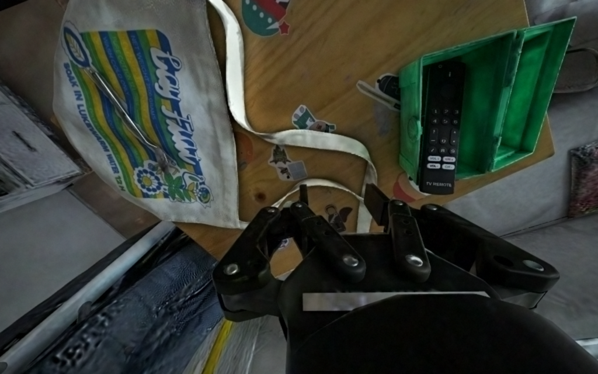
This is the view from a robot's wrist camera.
From the lens, the bag near (168,49) is about 23.6 cm away.
The photo places the black remote control near (440,142) at a depth of 20.7 cm.
The real-world distance between the bag near (168,49) and point (112,38) is approximately 7.3 cm.
The distance between the lens and point (532,214) is 83.8 cm.
Along the optical axis, point (301,147) lies beyond point (396,207) by 16.4 cm.
The range from the camera to point (112,38) is 23.5 cm.
